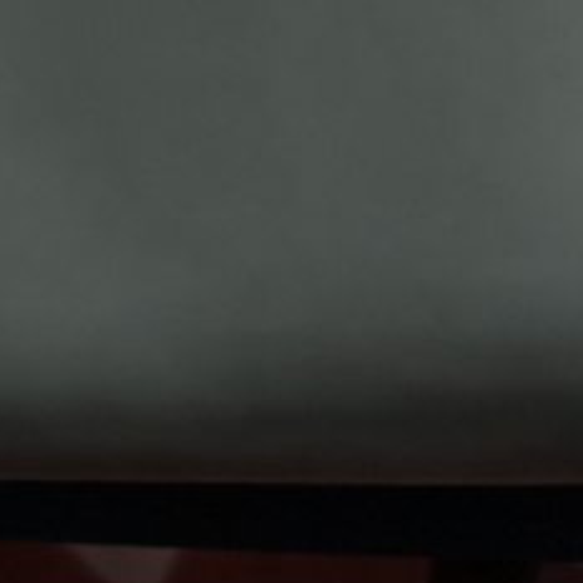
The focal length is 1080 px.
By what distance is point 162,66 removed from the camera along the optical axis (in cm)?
9.1

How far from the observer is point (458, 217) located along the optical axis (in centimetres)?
8.5

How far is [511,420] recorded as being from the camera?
0.295ft

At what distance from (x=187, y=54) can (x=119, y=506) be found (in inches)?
2.65

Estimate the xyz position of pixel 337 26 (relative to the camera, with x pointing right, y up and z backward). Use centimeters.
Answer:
(0.4, 2.2, -9.0)

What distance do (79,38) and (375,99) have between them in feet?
0.085

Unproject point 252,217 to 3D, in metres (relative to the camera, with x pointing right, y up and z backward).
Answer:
(-0.003, 0.006, -0.088)

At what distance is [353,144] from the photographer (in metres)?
0.088

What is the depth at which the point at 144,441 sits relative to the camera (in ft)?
0.307

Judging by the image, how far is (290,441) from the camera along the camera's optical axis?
9.3 cm

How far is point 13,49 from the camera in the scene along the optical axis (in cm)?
9.3

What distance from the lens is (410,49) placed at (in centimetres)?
8.9

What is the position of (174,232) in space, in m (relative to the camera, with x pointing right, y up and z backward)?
(-0.010, 0.005, -0.089)

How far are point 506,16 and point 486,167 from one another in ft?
0.044

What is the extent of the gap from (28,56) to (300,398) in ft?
0.122

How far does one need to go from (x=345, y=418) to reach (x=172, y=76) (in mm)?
32

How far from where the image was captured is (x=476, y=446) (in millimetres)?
93
